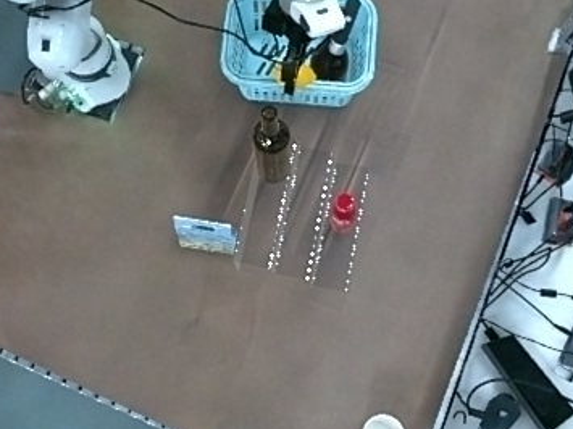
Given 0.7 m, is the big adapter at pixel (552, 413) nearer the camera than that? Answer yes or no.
no
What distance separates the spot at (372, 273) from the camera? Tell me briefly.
Roughly 1.67 m.
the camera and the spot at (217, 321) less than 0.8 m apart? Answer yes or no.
no
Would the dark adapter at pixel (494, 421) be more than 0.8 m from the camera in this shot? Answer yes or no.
yes
